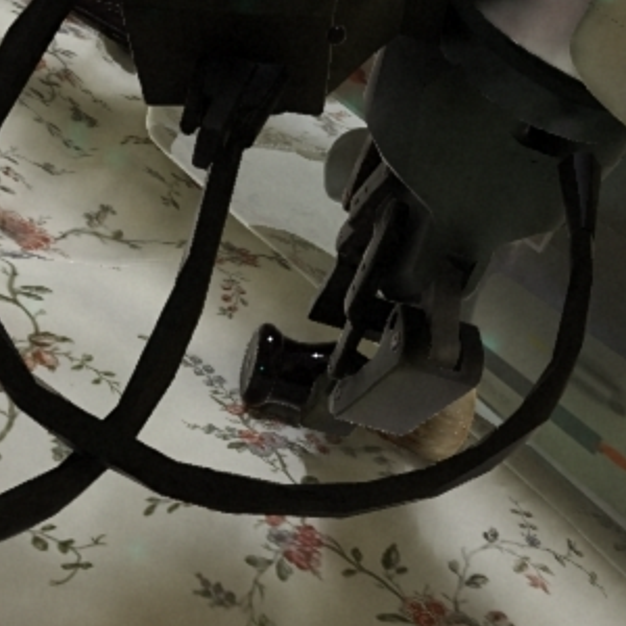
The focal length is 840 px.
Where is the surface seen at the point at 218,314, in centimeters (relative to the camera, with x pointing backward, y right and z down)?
(-40.5, -4.4, 0.2)

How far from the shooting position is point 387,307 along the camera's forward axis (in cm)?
28.8

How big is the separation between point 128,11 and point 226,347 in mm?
237

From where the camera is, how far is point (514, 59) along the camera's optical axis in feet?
0.68

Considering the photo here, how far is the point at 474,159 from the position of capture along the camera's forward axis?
22.4 cm

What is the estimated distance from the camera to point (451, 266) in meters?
0.25

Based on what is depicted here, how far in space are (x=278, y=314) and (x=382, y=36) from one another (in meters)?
0.24

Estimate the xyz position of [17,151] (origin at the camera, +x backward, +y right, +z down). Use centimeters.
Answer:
(-47.6, -15.5, -8.4)

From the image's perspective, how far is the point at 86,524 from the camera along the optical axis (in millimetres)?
252

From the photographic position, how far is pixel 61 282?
0.36 metres

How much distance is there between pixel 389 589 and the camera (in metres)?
0.28

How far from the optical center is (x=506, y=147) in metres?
0.22

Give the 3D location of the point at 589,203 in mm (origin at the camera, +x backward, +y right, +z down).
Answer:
(-189, 63, -25)

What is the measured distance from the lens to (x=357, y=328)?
0.28m
